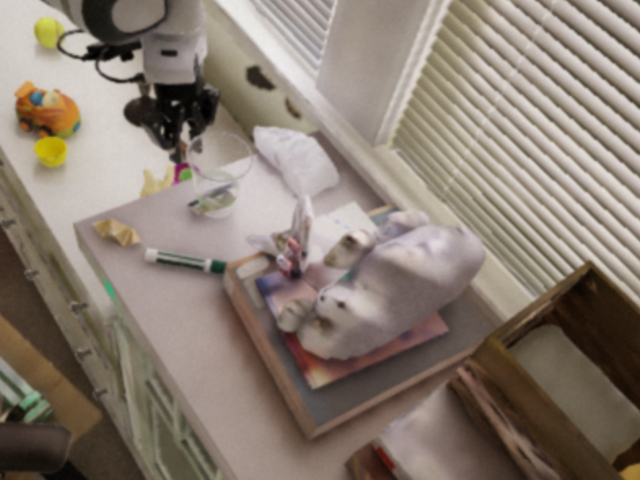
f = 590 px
camera range to the clear cup at (217, 186) (metres) = 0.82
the brown open-topped container at (533, 438)–the clear cup at (217, 186) distance (metres) = 0.51
more remote of the brown open-topped container at (533, 438) and the surface at (308, 82) = surface at (308, 82)
depth at the surface at (390, 96) (metres) = 0.87
distance camera to the surface at (197, 204) (metres) = 0.88
more distant of the surface at (619, 306) / the surface at (127, 213) = surface at (127, 213)
